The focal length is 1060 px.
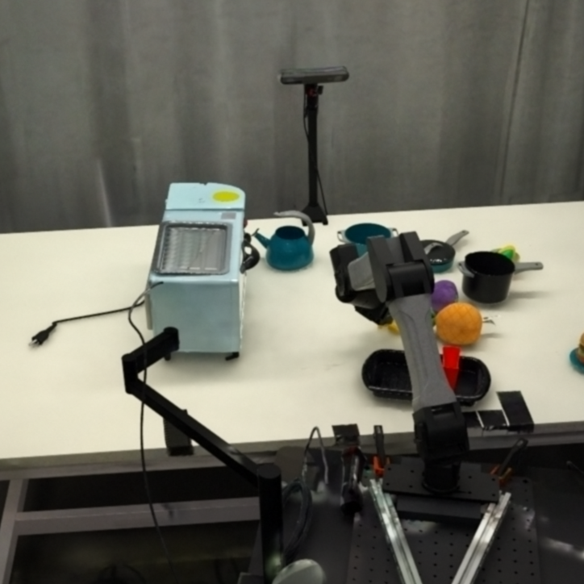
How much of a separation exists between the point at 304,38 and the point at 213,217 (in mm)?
656

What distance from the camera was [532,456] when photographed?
319.0cm

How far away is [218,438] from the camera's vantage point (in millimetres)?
1643

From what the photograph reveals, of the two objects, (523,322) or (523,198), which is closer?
(523,322)

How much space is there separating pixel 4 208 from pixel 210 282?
1028 mm

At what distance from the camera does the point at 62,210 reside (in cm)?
293.2

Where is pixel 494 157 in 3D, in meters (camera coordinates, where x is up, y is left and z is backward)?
(0.377, -0.569, -3.015)

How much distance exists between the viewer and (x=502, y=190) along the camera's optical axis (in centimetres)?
303.8

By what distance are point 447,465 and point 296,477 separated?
293mm

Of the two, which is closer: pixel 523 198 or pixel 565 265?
pixel 565 265

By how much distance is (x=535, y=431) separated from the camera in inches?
82.14

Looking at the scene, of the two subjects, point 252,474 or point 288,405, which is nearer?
point 252,474

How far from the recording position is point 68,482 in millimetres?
3098

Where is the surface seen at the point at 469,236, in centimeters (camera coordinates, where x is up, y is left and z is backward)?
(14.0, -45.2, -272.5)

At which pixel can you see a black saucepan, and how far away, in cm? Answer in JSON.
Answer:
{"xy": [478, 276], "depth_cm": 240.0}

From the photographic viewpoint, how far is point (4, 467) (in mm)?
2006

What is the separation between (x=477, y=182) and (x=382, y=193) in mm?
283

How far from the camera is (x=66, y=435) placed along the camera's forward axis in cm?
205.0
